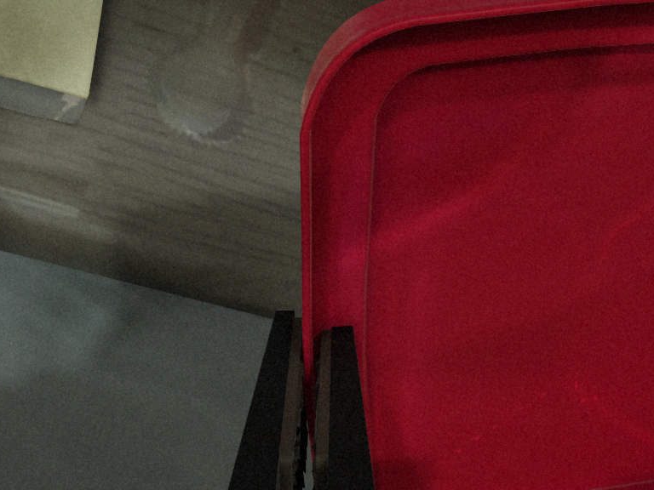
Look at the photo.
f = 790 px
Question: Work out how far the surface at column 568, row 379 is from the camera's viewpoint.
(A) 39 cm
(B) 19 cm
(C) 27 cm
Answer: (B) 19 cm

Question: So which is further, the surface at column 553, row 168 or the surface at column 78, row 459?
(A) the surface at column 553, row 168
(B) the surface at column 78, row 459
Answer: (B) the surface at column 78, row 459

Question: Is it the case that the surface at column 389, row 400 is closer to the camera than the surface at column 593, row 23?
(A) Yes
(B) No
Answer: (B) No

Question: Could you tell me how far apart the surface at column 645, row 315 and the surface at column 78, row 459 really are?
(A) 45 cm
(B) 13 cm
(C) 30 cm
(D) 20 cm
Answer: (C) 30 cm

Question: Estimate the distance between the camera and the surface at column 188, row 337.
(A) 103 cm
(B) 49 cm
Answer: (B) 49 cm

